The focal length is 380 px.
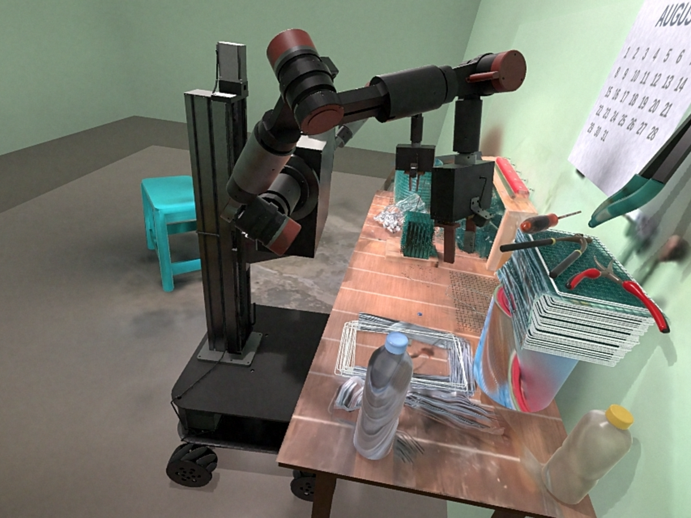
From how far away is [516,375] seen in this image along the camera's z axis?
743mm

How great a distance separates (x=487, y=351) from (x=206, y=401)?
35.67 inches

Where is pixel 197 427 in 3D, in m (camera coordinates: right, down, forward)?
(-0.509, 0.581, 1.349)

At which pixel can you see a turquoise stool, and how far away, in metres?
[172, 197], 2.180 metres

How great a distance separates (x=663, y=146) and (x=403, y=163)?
0.875m

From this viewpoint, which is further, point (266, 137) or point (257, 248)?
point (257, 248)

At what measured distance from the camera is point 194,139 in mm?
1031

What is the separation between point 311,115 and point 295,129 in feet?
0.356

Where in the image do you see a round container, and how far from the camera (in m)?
[494,363], 0.774 m

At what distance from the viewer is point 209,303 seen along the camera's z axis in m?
1.307

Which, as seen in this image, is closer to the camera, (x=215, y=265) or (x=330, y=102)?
(x=330, y=102)

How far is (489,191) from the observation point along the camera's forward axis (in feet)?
2.264

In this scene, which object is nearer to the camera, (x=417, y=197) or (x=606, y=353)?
(x=606, y=353)

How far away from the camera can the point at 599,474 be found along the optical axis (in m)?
0.578

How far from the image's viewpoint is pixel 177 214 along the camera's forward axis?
2121 mm

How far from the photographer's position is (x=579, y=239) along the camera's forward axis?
74.7 cm

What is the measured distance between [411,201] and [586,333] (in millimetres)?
1023

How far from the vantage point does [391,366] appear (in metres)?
0.567

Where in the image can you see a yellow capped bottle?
(594,460)

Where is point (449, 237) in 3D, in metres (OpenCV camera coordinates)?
(0.182, -0.038, 0.663)
